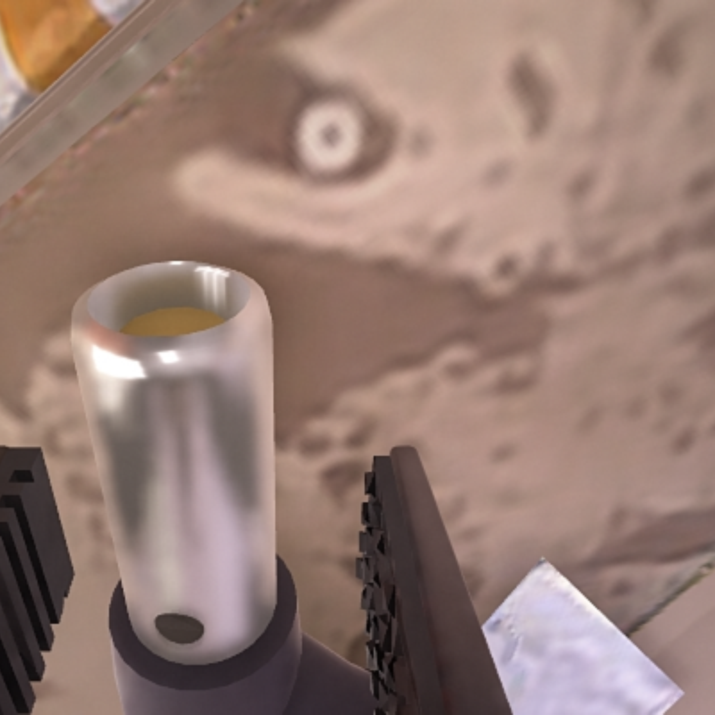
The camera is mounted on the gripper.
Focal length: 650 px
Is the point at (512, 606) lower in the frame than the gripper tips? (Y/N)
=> Y.
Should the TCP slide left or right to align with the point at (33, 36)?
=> Left.
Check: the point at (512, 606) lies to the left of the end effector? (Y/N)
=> N.
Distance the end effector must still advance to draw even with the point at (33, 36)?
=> 27.6cm.
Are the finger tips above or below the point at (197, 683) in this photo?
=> Above.
